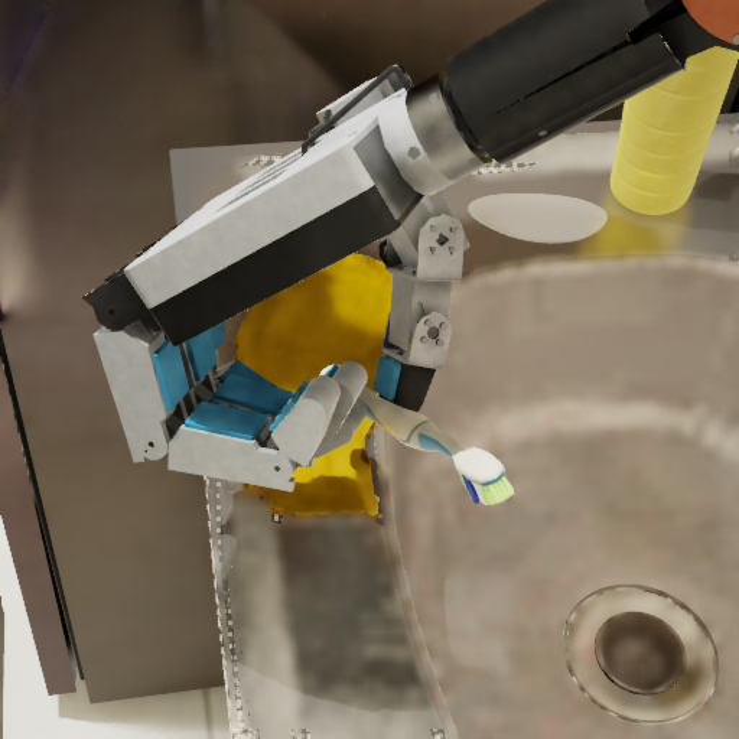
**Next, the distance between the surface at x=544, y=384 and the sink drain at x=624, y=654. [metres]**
0.194 m

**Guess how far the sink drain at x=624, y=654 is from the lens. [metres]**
0.818 m

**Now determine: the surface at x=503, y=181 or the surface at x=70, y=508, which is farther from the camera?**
the surface at x=70, y=508

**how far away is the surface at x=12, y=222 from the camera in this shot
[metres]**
0.998 m

